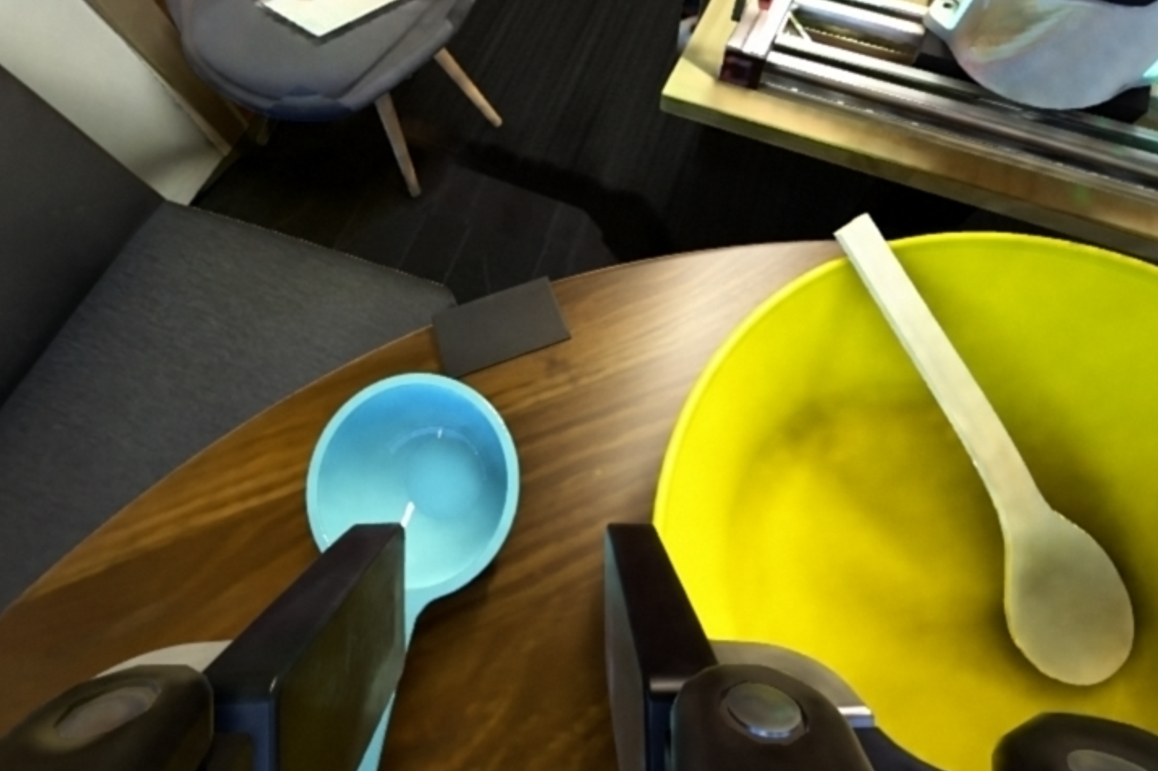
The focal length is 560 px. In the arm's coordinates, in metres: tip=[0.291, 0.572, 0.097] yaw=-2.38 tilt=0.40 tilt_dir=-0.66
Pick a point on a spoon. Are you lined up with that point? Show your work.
Spoon: pixel (1073, 616)
Going straight down, the gripper lands at: (558, 572)
Error right in the picture ≈ 0.151 m
Error up in the picture ≈ -0.011 m
Picture right, in the arm's axes = (cos(yaw), sin(yaw)) = (cos(-2.38), sin(-2.38)) = (-0.724, -0.690)
Picture up, in the arm's axes = (-sin(yaw), cos(yaw)) = (0.690, -0.724)
Move = error right × picture right + error up × picture up = 0.151 × (-0.724, -0.690) + (-0.011) × (0.690, -0.724) = (-0.117, -0.096) m
Goal = tip + move = (0.291, 0.572) + (-0.117, -0.096) = (0.174, 0.476) m
Distance to move = √((-0.117)² + (-0.096)²) = 0.151 m
Lined up (within 0.02 m)? 0.151 ≥ 0.02, so no
